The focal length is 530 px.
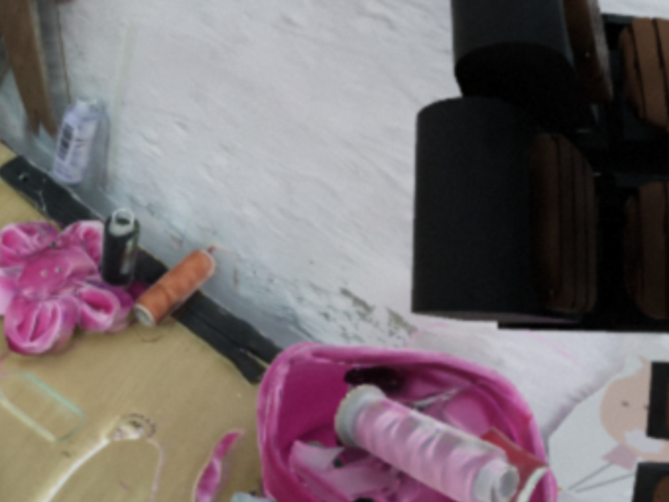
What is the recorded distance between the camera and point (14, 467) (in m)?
0.22

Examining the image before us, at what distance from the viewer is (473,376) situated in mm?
201

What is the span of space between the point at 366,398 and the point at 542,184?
5.29 inches

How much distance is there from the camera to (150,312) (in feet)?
0.94

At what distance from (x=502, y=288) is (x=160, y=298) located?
0.894 feet

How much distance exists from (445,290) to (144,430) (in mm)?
260

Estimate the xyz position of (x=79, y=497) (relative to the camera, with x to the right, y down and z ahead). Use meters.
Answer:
(-0.132, 0.118, 0.226)

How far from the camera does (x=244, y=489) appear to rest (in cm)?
26.0

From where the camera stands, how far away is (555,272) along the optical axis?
44mm

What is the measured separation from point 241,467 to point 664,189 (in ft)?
0.86

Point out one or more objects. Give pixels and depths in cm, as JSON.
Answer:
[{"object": "pink thread spool", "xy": [355, 420], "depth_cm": 16.3}, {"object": "pink fabric flower", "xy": [36, 325], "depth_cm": 25.9}]

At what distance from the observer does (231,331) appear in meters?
0.31

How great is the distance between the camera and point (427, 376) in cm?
20.2

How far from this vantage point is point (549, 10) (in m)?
0.04

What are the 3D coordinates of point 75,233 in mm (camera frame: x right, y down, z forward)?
(-157, -14, 296)
